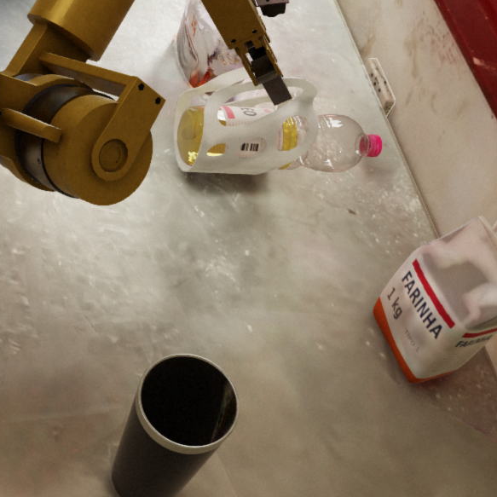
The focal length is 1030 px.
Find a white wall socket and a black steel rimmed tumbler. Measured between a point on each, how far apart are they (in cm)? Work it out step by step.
White wall socket: pixel (374, 63), depth ~ 142.6 cm
Black steel rimmed tumbler: pixel (147, 459), depth ~ 88.3 cm
Offset in the image plane ~ 52.0 cm
Depth offset = 142.6 - 88.3 = 54.3 cm
Total distance = sqrt(offset in the image plane**2 + depth offset**2) = sqrt(52.0**2 + 54.3**2) = 75.2 cm
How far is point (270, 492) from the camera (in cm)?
102.9
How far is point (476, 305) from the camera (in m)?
1.05
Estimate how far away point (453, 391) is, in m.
1.16
